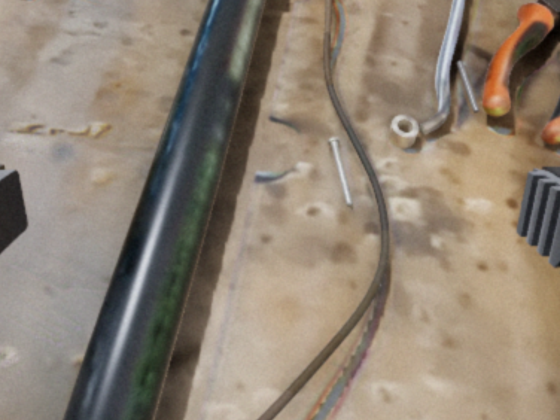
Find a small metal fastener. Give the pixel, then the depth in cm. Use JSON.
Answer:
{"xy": [347, 195], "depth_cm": 28.6}

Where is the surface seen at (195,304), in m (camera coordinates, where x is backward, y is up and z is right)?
(-0.257, -0.047, -0.042)

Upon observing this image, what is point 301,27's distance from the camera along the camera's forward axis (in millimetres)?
354

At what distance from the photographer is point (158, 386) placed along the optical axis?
0.706ft

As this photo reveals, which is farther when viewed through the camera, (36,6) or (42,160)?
(36,6)

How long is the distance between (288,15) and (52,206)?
20.1 cm

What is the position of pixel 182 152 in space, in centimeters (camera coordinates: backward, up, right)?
(-25.7, 2.8, -4.8)

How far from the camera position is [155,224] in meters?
0.24

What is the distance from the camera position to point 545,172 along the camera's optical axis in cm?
9.4

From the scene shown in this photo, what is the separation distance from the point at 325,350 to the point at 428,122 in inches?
6.05

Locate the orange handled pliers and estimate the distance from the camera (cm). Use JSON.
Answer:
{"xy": [550, 5], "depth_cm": 34.4}

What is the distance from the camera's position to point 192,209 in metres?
0.25

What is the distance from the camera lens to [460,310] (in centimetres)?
26.1

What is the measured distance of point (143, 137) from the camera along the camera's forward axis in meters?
0.30

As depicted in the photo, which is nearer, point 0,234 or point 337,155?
point 0,234

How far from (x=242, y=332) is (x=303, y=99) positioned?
0.496 feet

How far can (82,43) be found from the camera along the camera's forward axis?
0.34m

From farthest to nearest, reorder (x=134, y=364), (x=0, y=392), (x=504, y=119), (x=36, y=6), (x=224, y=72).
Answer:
1. (x=36, y=6)
2. (x=504, y=119)
3. (x=224, y=72)
4. (x=0, y=392)
5. (x=134, y=364)

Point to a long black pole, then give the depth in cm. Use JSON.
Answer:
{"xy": [96, 413], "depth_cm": 19.7}

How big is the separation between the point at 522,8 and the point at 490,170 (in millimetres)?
127
